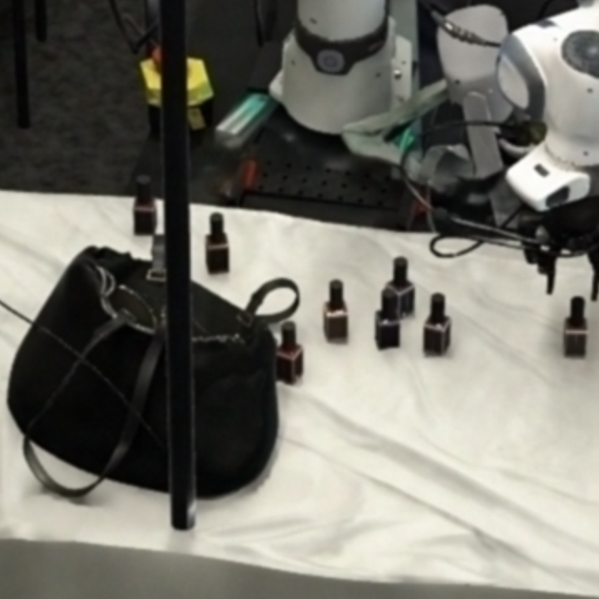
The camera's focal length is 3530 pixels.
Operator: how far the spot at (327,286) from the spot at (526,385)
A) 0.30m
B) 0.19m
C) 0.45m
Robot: A
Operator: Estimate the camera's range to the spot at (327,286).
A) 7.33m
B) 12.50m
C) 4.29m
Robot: C
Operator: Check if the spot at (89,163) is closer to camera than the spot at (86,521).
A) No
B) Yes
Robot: A
